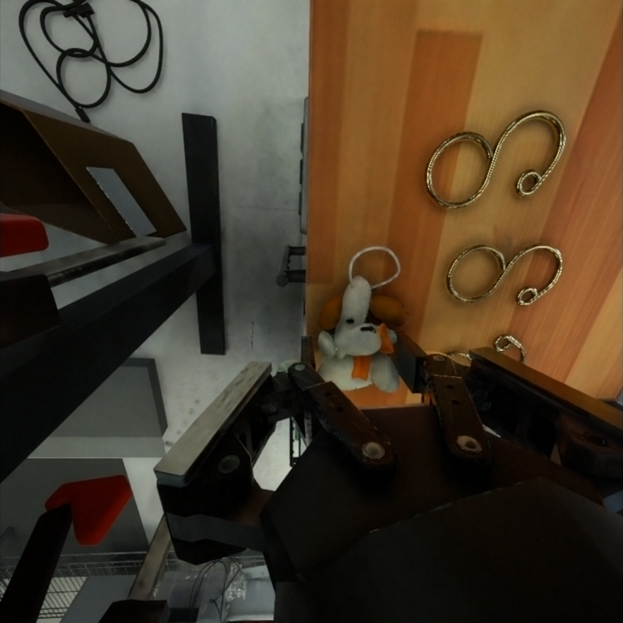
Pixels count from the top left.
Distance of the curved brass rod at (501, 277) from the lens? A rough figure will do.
16 cm

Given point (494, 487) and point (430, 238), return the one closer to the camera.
point (494, 487)

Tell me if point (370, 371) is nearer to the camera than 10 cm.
no

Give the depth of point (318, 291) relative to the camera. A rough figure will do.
16 cm

